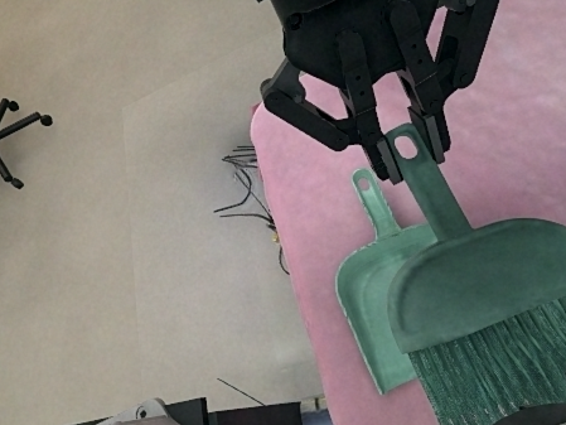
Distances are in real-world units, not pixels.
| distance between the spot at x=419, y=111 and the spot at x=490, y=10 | 5.8 cm. |
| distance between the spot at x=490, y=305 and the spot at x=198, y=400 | 29.7 cm. |
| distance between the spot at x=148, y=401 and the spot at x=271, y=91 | 36.4 cm. |
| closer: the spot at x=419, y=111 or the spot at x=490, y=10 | The spot at x=490, y=10. |
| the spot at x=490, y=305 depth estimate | 23.5 cm. |
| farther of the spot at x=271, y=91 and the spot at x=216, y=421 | The spot at x=216, y=421. |
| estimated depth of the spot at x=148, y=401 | 40.1 cm. |
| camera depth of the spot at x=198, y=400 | 39.1 cm. |
